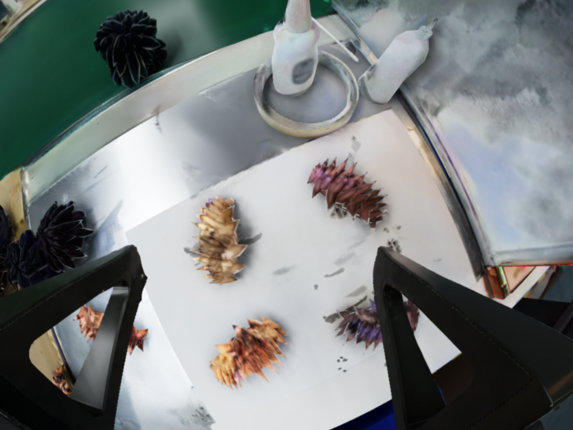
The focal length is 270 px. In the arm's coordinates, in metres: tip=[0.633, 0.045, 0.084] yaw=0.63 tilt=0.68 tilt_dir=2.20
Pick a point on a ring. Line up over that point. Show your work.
Ring: at (259, 81)
Where the gripper would land: (266, 259)
Gap right in the picture ~ -0.007 m
Gap up in the picture ~ 0.139 m
Picture right, in the arm's axes = (cos(yaw), sin(yaw)) = (cos(0.63), sin(0.63)) = (0.808, 0.589)
Picture up, in the arm's axes = (-sin(yaw), cos(yaw)) = (-0.589, 0.808)
Move = gap right * picture right + gap up * picture up = -0.007 * (0.808, 0.589) + 0.139 * (-0.589, 0.808) = (-0.088, 0.108) m
Goal = tip + move = (0.633, 0.045) + (-0.088, 0.108) = (0.545, 0.153) m
Distance to move = sqrt((-0.088)**2 + 0.108**2) = 0.139 m
Lined up already (within 0.02 m)? 0.139 >= 0.02, so no
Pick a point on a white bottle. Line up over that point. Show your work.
White bottle: at (287, 80)
Where the gripper would land: (266, 259)
Gap right in the picture ~ 0.015 m
Gap up in the picture ~ 0.133 m
Picture right, in the arm's axes = (cos(yaw), sin(yaw)) = (cos(0.63), sin(0.63)) = (0.808, 0.589)
Picture up, in the arm's axes = (-sin(yaw), cos(yaw)) = (-0.589, 0.808)
Move = gap right * picture right + gap up * picture up = 0.015 * (0.808, 0.589) + 0.133 * (-0.589, 0.808) = (-0.066, 0.116) m
Goal = tip + move = (0.633, 0.045) + (-0.066, 0.116) = (0.567, 0.161) m
Distance to move = sqrt((-0.066)**2 + 0.116**2) = 0.133 m
Lined up already (within 0.02 m)? 0.133 >= 0.02, so no
